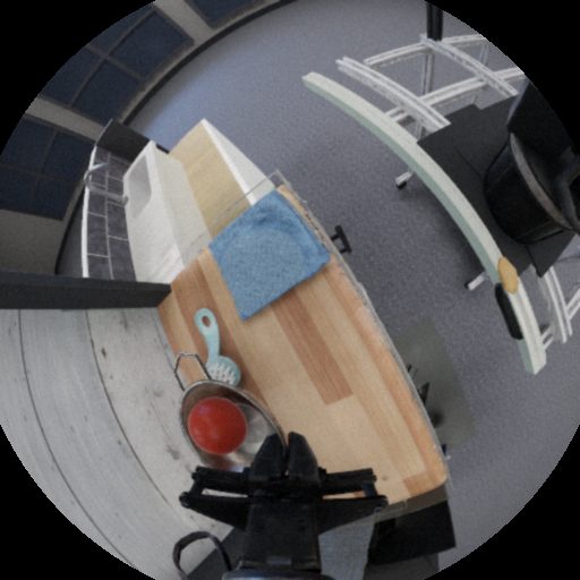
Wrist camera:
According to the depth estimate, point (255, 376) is 224 mm from the camera.
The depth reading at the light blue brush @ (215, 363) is 221 mm.
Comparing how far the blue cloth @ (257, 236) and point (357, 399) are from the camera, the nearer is point (357, 399).
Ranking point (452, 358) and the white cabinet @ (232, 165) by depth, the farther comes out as point (452, 358).
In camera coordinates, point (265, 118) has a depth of 943 mm.
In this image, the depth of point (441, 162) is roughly 150 mm.
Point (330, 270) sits 200 mm from the camera.
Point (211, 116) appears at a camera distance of 1110 mm.
